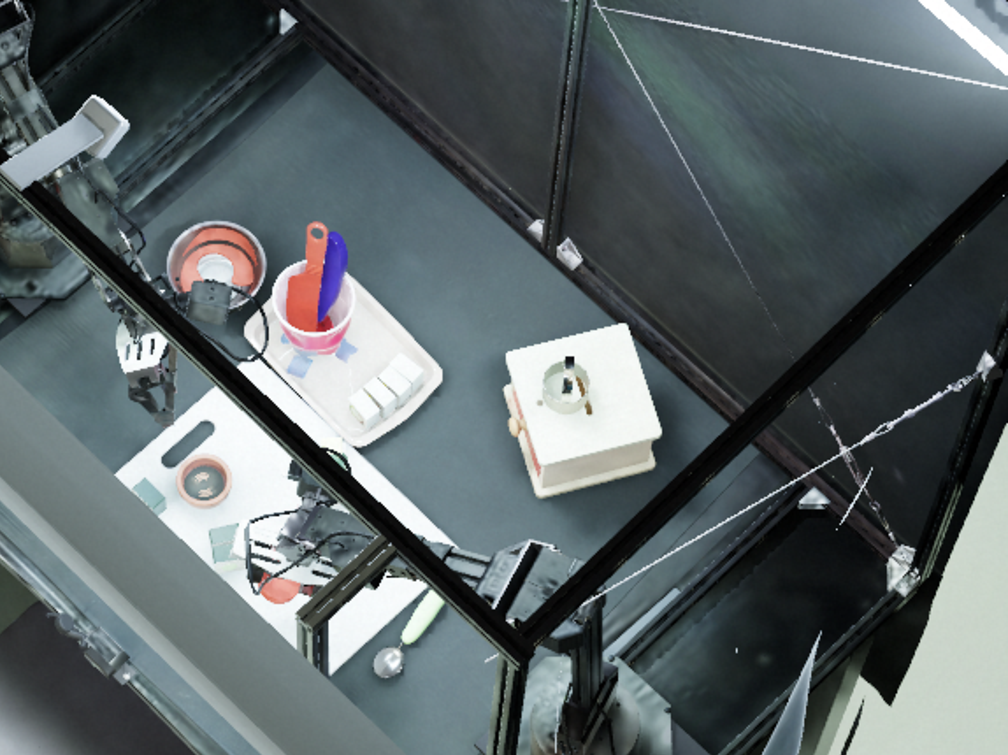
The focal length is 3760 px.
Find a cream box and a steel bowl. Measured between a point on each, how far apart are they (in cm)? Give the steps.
Cream box: pixel (552, 467), depth ≈ 446.0 cm
Steel bowl: pixel (206, 264), depth ≈ 462.7 cm
Difference across the image ≈ 48.8 cm
Depth difference = 462.7 - 446.0 = 16.7 cm
Straight-line distance = √(difference across the image² + depth difference²) = √(48.8² + 16.7²) = 51.6 cm
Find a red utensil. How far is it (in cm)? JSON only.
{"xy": [297, 299], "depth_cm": 452.4}
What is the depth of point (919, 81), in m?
3.63
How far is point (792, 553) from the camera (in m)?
4.50
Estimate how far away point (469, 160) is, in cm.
469.0
